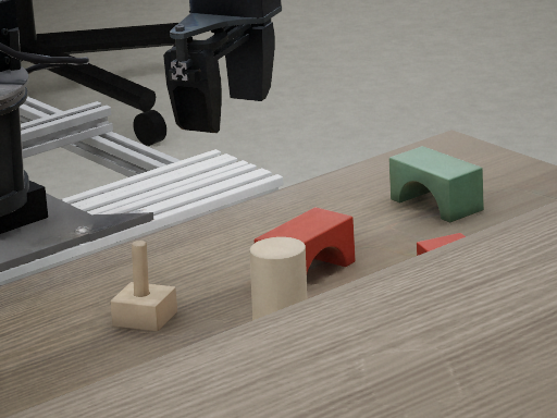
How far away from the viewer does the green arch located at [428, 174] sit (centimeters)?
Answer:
Approximately 145 centimetres
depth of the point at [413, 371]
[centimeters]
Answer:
Approximately 95 centimetres
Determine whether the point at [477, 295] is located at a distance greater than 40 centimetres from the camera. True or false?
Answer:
True
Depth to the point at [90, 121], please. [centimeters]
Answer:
Approximately 172 centimetres
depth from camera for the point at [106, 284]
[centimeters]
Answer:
Approximately 139 centimetres
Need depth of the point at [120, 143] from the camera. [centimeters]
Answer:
Approximately 172 centimetres
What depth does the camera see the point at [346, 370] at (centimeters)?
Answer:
Approximately 95 centimetres
